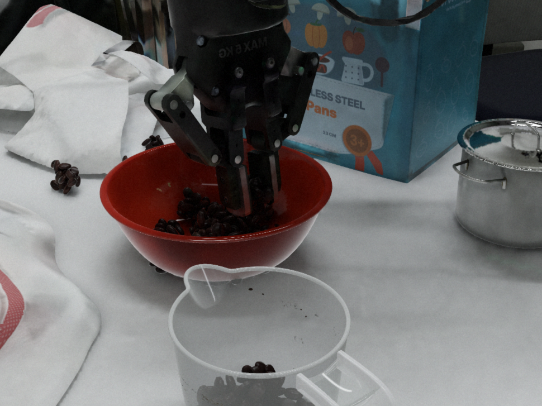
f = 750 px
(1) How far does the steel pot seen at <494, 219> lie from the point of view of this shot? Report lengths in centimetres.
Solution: 55.0 cm
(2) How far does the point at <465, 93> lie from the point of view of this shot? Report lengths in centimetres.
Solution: 71.1 cm
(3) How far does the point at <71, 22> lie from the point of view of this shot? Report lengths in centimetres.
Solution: 85.4 cm
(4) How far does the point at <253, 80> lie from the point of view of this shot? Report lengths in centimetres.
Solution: 48.2 cm
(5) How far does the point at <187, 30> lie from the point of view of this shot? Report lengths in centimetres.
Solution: 44.6 cm
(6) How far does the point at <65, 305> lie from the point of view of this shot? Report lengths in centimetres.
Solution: 46.9 cm
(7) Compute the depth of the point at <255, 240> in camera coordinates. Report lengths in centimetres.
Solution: 46.6 cm
